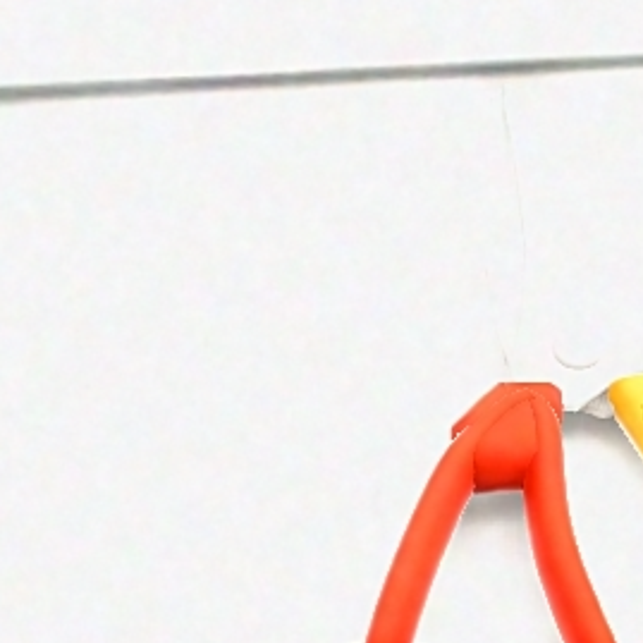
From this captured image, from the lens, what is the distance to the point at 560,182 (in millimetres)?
305

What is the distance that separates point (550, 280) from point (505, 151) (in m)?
0.043

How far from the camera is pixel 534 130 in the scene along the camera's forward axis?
31.7 centimetres

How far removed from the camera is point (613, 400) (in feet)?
0.868

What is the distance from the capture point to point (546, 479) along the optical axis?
247 millimetres

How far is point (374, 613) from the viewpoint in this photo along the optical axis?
233 mm

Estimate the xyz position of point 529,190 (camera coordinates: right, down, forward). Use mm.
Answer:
(43, -27, 303)

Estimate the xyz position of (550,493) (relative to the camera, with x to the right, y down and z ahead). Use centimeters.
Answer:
(3.8, 2.8, 24.5)

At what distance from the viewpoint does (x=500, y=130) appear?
0.321 m

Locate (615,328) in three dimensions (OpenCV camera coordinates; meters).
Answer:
(0.055, 0.001, 0.275)

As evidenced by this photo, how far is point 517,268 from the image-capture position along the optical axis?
0.290 m

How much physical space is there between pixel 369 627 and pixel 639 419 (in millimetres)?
63

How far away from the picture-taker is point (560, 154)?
1.021 feet

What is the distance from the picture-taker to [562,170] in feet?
1.008
